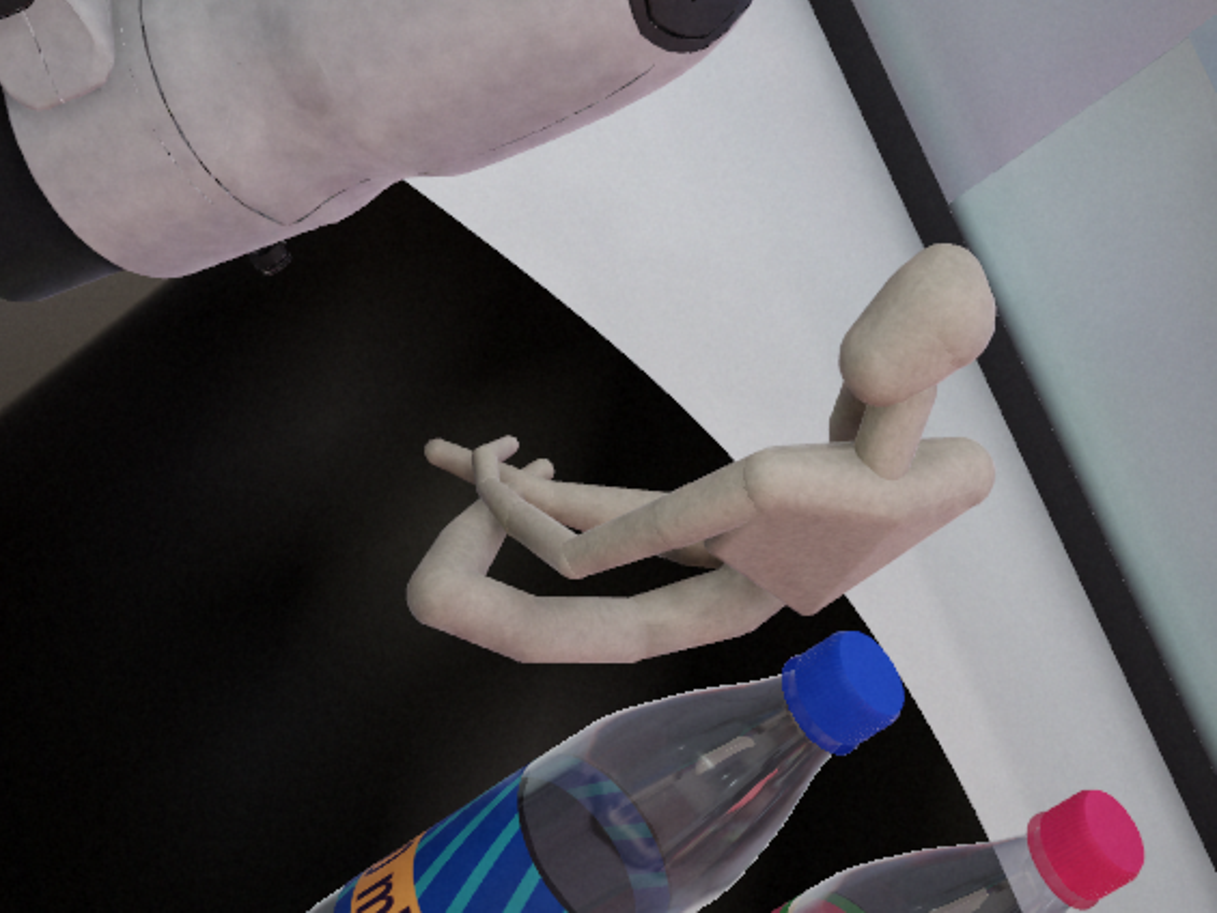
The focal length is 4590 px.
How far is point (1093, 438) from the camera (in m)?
2.80
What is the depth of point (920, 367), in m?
1.50
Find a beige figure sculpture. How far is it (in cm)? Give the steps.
Location: (836, 511)
Opposite edges: (409, 610), (932, 406)
Apparent span = √((932 - 409)² + (610 - 406)²) = 561 px
Real span ≈ 19.2 cm
Depth = focal length × real span / apparent span = 4590 × 19.2 / 561 = 157.1 cm
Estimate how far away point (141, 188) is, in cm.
107.4
